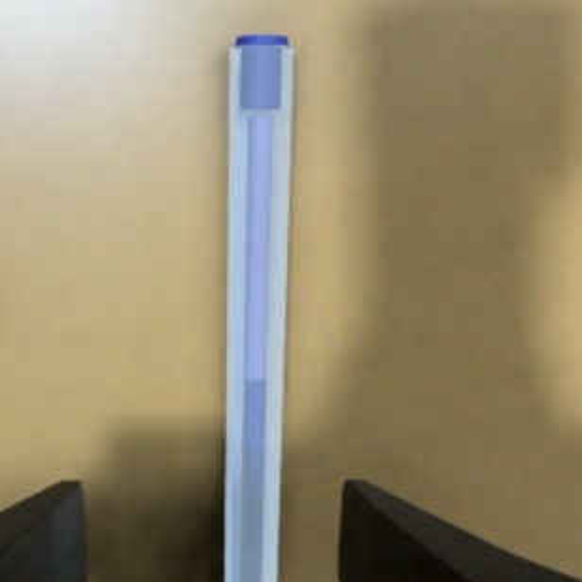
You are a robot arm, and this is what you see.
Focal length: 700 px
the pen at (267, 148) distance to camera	9cm
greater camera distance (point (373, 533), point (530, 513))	point (530, 513)
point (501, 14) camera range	10cm
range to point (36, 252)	10cm
